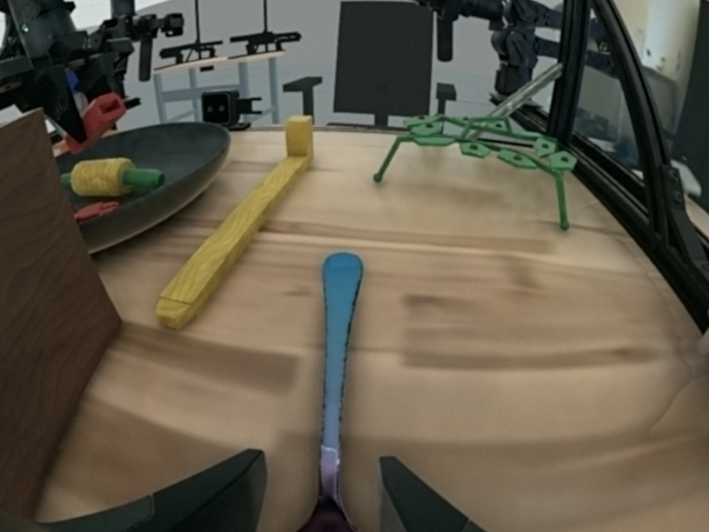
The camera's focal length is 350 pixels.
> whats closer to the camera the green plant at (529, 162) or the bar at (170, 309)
The bar
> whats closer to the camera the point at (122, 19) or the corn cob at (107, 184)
The corn cob at (107, 184)
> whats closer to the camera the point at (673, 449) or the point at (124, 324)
The point at (673, 449)
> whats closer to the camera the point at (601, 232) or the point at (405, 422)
The point at (405, 422)
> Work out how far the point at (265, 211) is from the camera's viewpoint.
Roughly 21.9 centimetres
